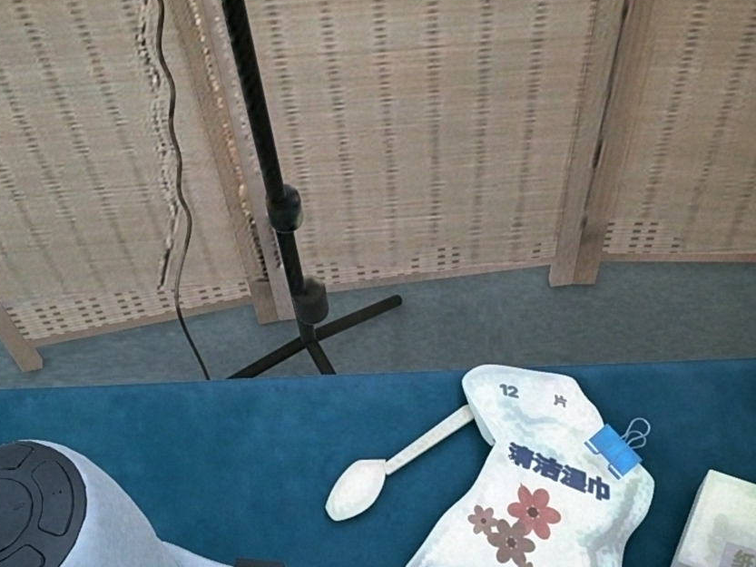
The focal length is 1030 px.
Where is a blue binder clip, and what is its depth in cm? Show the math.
Location: (621, 461)
Edges: (605, 459), (648, 422)
Size in the image = √((648 - 605)² + (459 - 422)²) = 57 px
True size ≈ 3.8 cm
Depth = focal length · true size / size in the image = 1030 · 3.8 / 57 = 68.7 cm
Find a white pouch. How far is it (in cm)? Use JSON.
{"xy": [531, 512], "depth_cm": 67.6}
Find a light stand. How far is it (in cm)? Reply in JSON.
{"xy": [309, 288], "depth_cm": 136.1}
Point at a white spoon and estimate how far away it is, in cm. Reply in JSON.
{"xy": [368, 481], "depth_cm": 73.1}
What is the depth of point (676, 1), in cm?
115.7
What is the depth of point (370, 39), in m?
1.185
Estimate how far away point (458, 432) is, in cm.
74.5
